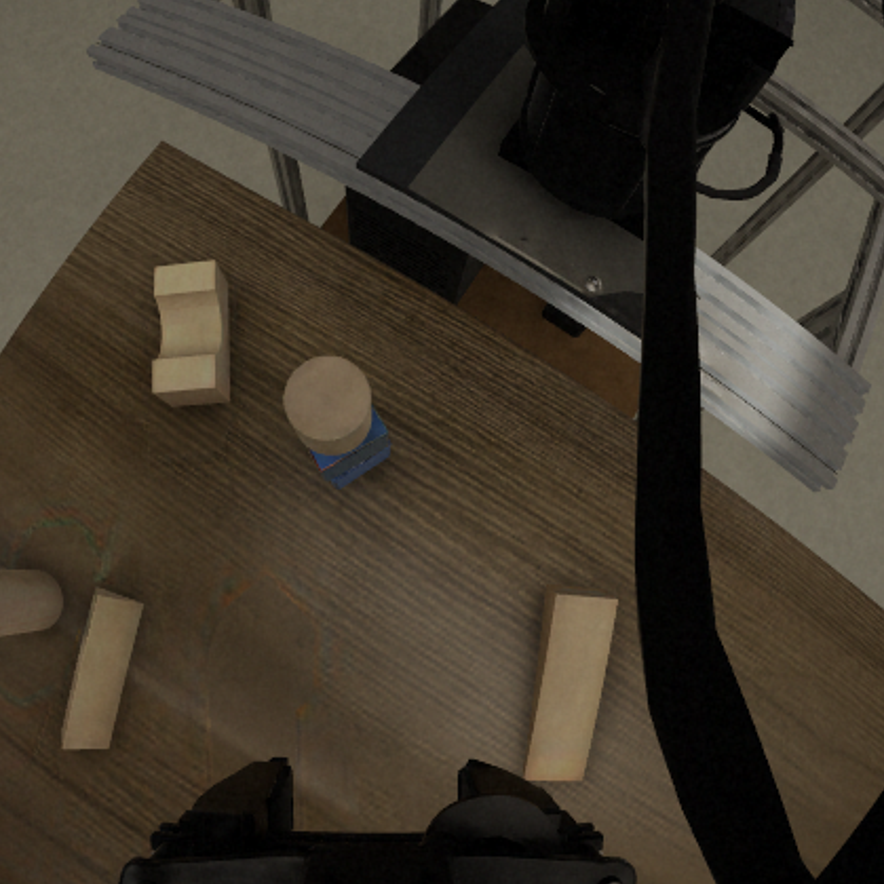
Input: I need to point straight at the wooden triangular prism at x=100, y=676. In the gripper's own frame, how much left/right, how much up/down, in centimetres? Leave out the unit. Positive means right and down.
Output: (-12.6, -1.6)
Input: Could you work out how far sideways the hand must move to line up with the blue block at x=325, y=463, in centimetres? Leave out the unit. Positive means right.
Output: -1.9
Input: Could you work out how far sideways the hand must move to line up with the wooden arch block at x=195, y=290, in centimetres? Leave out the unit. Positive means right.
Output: -8.1
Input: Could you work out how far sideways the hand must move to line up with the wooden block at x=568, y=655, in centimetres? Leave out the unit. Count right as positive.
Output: +8.4
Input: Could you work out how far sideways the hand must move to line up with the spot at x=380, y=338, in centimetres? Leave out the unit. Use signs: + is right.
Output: +0.2
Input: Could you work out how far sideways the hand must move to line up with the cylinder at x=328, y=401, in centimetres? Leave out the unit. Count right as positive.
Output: -1.6
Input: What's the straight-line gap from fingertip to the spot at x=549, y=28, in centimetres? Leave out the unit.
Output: 28.7
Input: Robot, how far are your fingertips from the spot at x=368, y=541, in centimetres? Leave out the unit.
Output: 14.5
